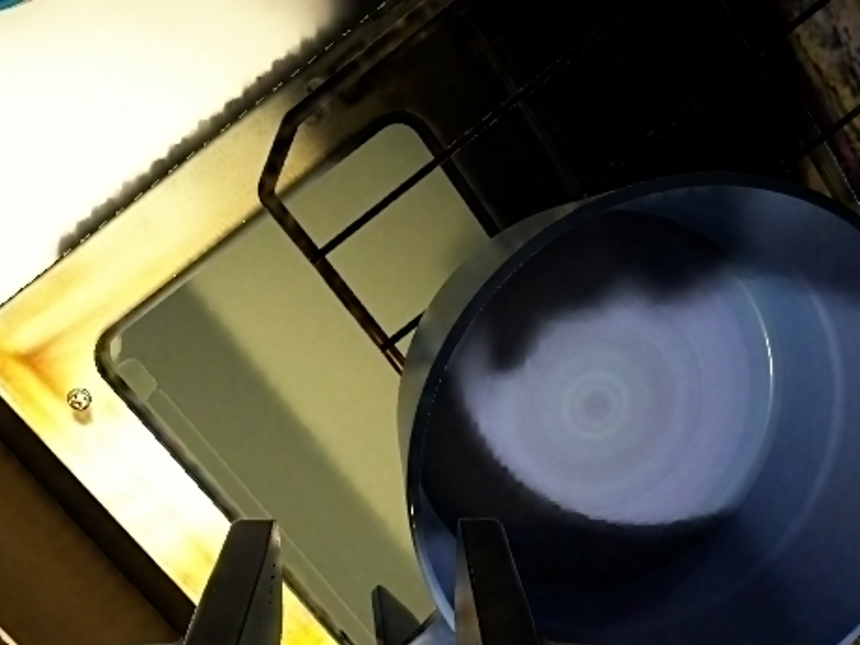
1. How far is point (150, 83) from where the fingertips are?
roughly 24.4 cm
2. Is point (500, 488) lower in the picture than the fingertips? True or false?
false
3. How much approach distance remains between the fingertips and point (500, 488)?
roughly 6.0 cm
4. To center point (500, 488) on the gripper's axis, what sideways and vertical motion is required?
3.2 cm to the right and 1.8 cm down
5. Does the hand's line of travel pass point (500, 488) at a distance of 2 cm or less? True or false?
false
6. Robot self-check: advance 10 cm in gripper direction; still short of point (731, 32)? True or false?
true
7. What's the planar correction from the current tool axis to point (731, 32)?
12.3 cm to the right and 9.8 cm up
